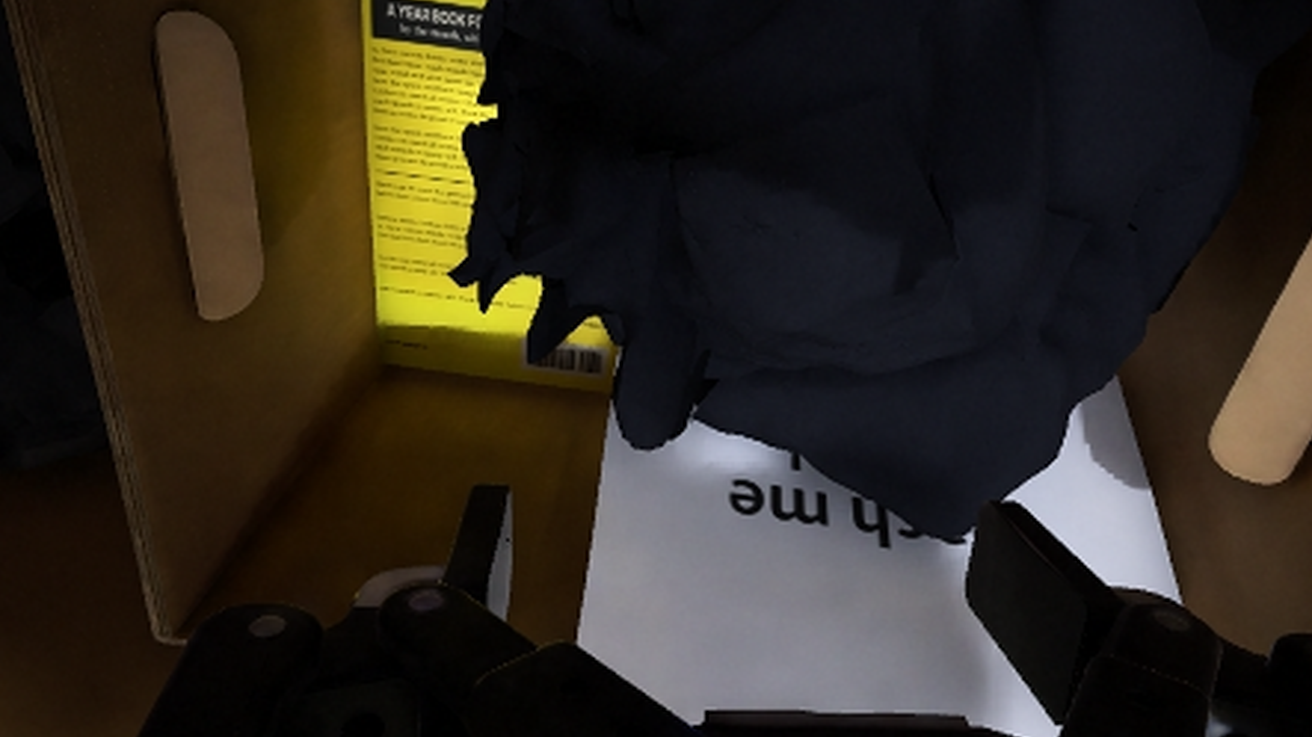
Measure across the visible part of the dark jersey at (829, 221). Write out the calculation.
Actual span ~ 27.4 cm
Endpoints: (470, 221), (1220, 221)
Span in pixels = 1220 - 470 = 750 px
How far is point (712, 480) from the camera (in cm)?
34.4
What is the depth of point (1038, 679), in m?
0.14
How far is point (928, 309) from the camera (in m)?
0.26
